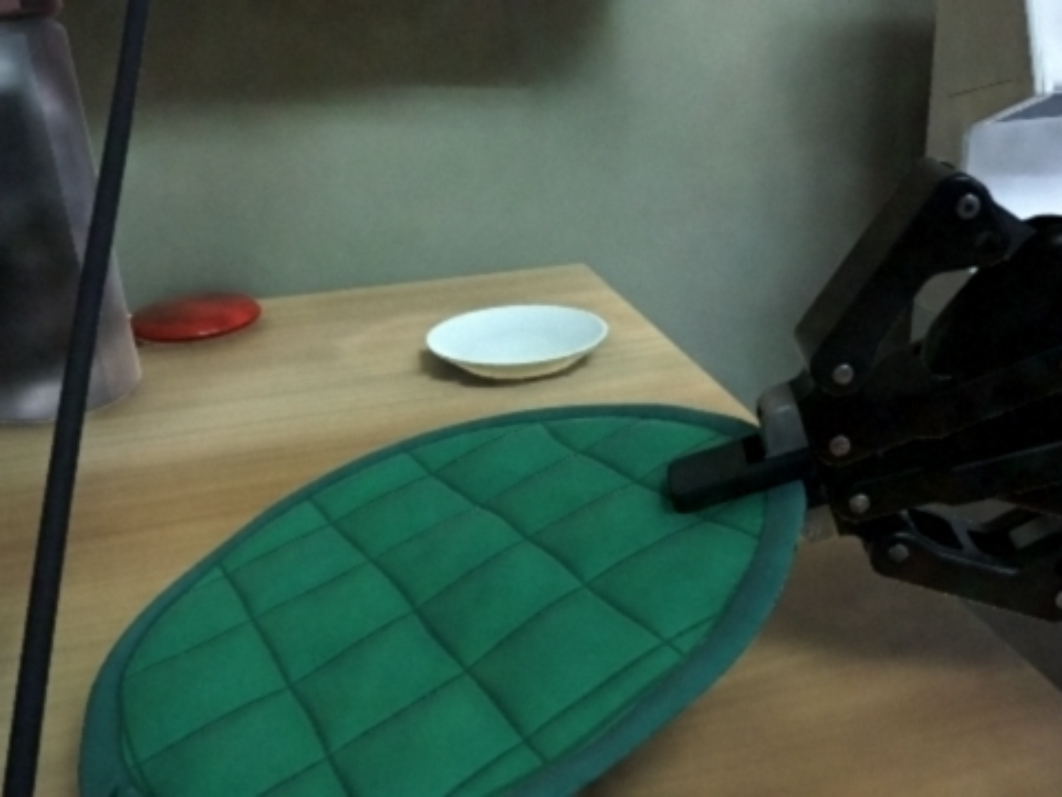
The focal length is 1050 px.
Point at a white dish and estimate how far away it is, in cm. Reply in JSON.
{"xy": [518, 346], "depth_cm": 55.9}
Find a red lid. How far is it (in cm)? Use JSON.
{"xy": [191, 308], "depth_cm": 61.9}
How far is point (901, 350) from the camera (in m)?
0.279
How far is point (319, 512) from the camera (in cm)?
33.6
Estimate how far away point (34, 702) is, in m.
0.180
